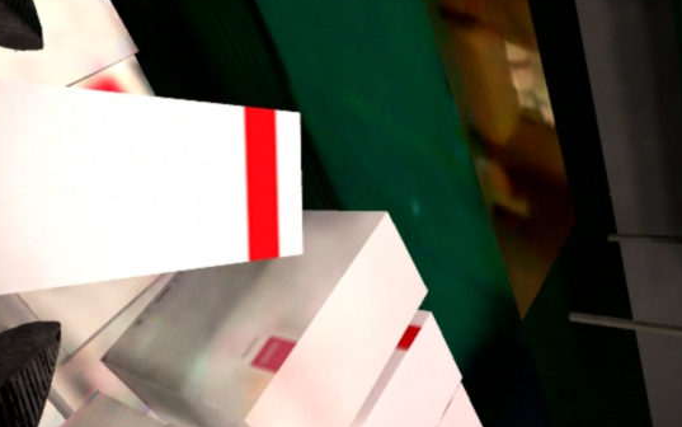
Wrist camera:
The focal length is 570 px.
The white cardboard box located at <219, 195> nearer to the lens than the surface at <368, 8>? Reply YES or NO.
YES.

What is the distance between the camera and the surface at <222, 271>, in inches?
Roughly 13.1in.

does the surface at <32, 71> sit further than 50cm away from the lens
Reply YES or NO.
NO.

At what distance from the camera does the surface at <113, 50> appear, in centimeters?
Roughly 32.3cm.

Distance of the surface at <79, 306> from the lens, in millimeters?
Roughly 307mm.

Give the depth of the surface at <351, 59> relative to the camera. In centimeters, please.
Roughly 89.6cm.

